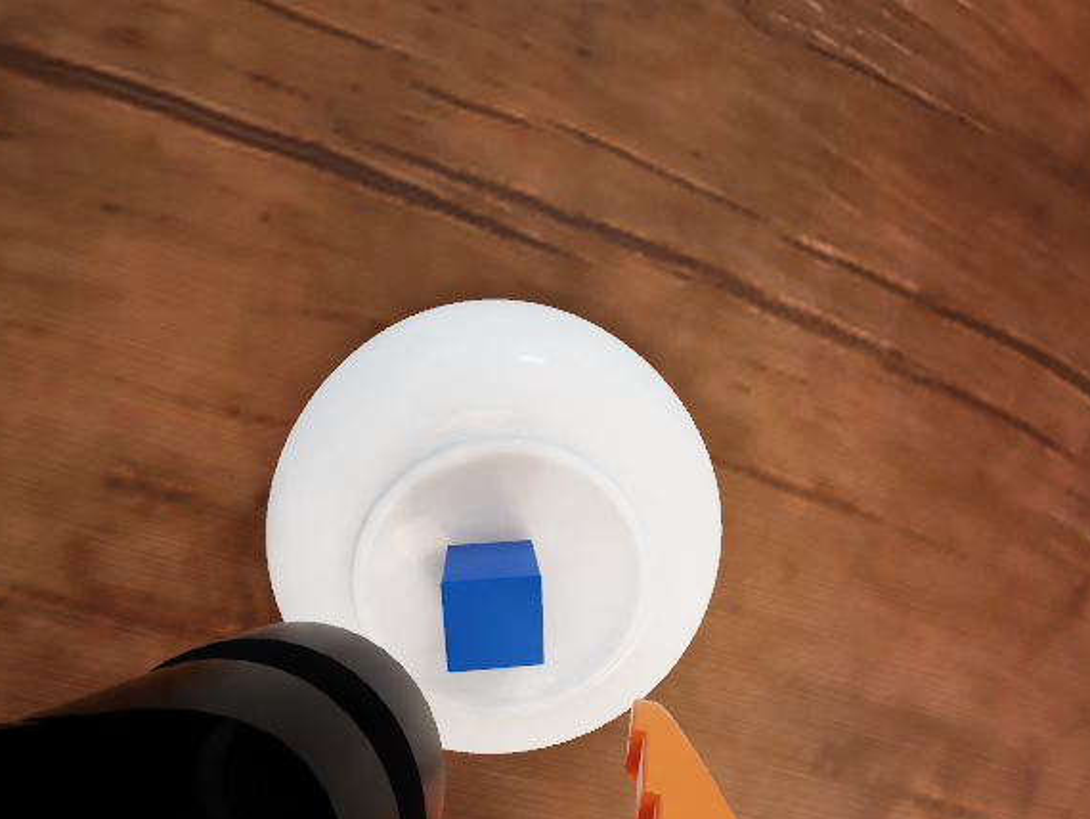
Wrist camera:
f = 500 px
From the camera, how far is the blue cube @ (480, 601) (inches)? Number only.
3.8

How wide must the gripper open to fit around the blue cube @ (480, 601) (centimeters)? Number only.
1.9

